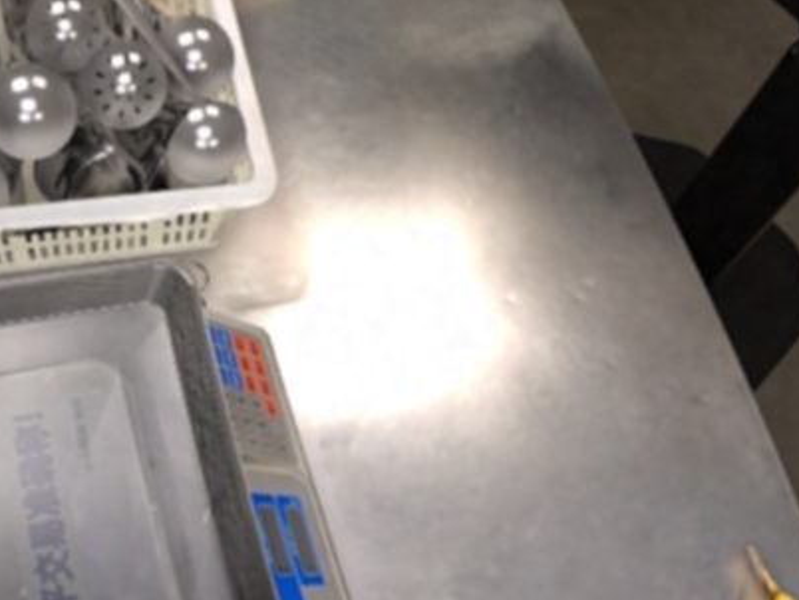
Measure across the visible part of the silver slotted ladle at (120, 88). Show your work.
Physical size ~ 7.0 cm
Edge pixels: (102, 120), (145, 46)
Apparent size = sqrt((145 - 102)**2 + (120 - 46)**2) = 86 px
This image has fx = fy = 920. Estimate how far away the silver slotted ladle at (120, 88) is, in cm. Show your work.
Distance from the camera = focal length * physical size / apparent size = 920 * 7.0 / 86 = 74.9 cm
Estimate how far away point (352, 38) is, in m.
1.031
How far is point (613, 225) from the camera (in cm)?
95.3
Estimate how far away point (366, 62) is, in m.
1.013
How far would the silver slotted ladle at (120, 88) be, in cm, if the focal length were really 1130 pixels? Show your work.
Distance from the camera = focal length * physical size / apparent size = 1130 * 7.0 / 86 = 92.0 cm
